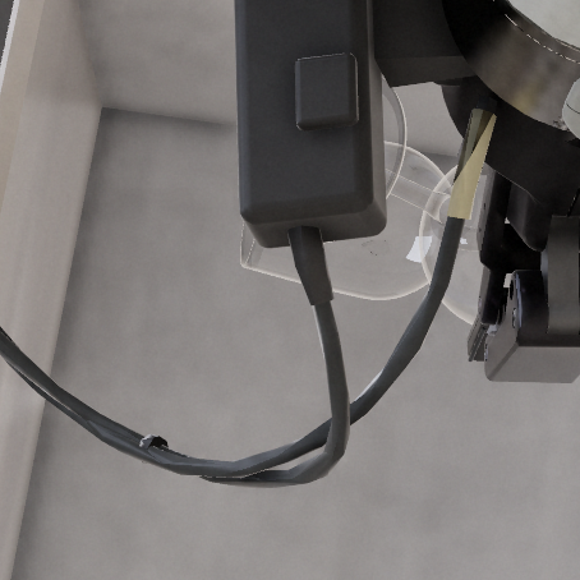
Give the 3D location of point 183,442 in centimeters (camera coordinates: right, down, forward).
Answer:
(-3.9, 5.5, 165.2)

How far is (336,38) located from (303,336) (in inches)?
17.49

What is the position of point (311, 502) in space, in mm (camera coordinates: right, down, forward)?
(8, 76, 1643)

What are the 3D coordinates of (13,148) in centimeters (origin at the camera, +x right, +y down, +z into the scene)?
(-9.1, -4.6, 151.3)

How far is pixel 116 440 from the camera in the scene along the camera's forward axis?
4.333ft

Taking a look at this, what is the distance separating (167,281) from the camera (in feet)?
5.49

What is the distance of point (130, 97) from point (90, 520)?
0.16 metres

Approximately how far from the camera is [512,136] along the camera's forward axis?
1259 mm

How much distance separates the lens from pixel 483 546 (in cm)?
163.5

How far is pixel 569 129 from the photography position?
1229 mm

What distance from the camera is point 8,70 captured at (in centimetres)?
152.3

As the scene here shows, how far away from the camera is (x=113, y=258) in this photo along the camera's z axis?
167.7 centimetres

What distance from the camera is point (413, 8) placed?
4.067 feet

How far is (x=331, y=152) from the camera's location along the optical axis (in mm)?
1215

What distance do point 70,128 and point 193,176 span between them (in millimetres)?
73
